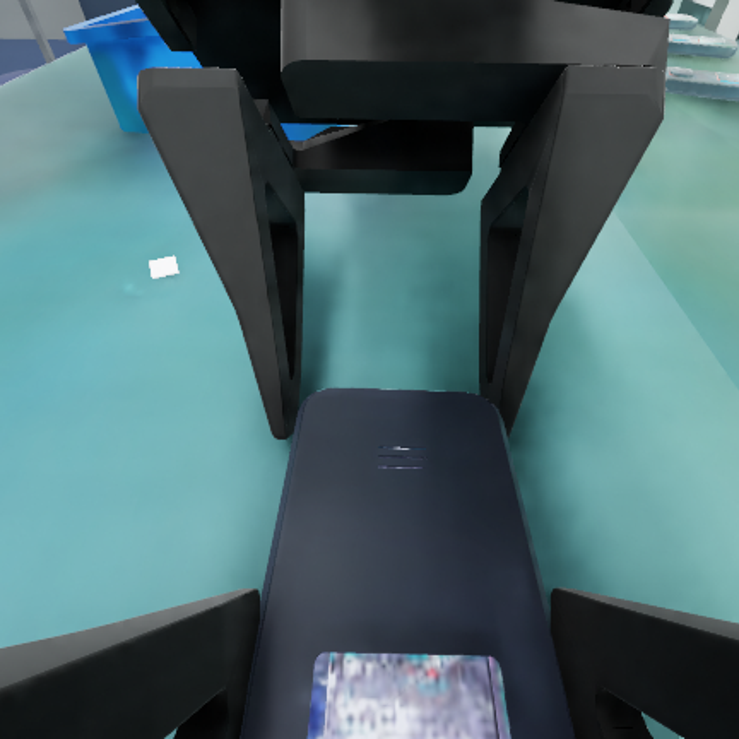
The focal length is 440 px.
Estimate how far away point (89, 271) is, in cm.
17.9
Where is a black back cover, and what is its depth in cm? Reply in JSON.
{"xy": [402, 536], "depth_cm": 7.9}
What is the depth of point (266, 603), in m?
0.071
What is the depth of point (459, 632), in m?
0.069
